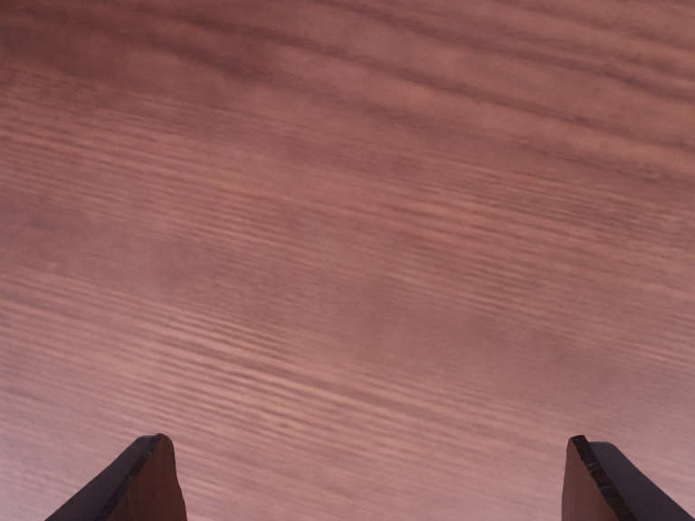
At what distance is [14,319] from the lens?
223mm

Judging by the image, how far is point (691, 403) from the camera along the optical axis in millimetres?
193

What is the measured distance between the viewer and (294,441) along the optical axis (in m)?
0.212

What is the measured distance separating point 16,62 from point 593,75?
144mm

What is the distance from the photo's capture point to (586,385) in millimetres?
197

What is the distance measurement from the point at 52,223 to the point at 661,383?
15.8 cm

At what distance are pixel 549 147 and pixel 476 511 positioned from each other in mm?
91

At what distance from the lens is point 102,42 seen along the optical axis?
20.9 centimetres

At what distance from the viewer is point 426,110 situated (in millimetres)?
196

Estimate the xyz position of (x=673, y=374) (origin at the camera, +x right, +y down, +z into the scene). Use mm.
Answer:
(76, 27, 193)

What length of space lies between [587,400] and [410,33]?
9.7 cm

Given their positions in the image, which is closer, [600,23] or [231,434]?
[600,23]

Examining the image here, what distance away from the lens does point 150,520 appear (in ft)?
0.283

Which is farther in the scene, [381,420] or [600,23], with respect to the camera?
[381,420]

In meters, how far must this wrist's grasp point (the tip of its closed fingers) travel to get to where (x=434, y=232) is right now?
0.108

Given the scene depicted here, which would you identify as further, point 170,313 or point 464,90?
point 170,313

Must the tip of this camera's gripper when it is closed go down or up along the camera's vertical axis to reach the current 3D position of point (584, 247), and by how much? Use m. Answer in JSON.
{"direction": "up", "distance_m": 0.029}

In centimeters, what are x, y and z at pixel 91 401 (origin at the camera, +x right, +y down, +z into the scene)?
(-6.9, 3.8, 22.2)

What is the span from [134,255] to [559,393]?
0.369 feet

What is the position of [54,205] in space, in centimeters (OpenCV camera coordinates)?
(-7.7, -1.4, 21.7)

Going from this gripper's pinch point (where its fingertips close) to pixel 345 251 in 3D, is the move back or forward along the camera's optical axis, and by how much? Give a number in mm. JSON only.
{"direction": "forward", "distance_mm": 106}

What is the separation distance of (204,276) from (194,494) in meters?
0.059

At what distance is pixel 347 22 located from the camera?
0.197 meters

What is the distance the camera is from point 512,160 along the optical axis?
0.194m

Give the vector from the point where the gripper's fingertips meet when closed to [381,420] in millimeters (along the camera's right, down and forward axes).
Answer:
(5, 14, 109)
